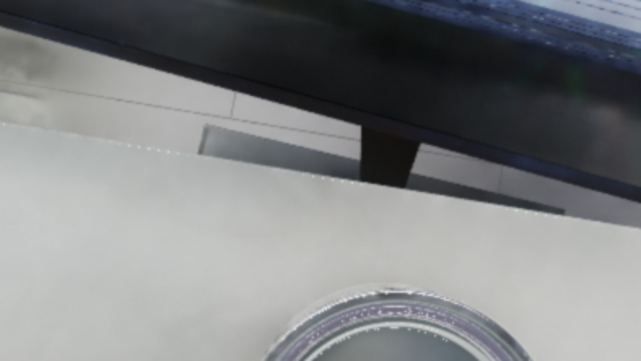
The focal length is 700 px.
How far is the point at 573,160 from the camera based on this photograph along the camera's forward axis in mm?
327

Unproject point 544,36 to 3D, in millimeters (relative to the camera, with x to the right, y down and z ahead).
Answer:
(104, -66, 324)

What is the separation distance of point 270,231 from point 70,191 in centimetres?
8.3

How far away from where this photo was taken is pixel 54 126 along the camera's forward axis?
47.02 inches

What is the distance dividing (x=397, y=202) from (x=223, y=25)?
5.26 inches

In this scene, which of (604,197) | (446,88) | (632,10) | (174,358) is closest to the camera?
(174,358)

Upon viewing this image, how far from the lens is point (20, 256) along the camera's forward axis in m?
0.285

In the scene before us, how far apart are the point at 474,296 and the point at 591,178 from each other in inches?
3.98

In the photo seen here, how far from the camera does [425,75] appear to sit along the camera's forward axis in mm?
339

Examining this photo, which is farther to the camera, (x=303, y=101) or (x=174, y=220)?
(x=303, y=101)

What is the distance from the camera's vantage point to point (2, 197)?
11.43 inches

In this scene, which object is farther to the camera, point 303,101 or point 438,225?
point 303,101

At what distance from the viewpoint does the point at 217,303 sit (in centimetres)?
27.8

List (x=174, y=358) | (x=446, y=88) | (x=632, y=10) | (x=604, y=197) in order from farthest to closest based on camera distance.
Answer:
1. (x=604, y=197)
2. (x=446, y=88)
3. (x=632, y=10)
4. (x=174, y=358)

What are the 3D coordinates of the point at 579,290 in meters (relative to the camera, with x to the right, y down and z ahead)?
(0.104, 0.044, 0.272)

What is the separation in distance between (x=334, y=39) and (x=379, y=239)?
0.114 meters

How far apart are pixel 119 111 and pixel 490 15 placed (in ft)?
3.161

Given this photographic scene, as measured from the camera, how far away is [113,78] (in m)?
1.207

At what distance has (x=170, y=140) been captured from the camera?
46.47 inches

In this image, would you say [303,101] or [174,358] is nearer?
[174,358]

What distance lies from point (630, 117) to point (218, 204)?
0.198 metres

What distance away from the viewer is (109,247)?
11.19 inches

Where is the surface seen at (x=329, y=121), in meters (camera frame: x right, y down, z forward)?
(0.016, -0.097, 1.175)
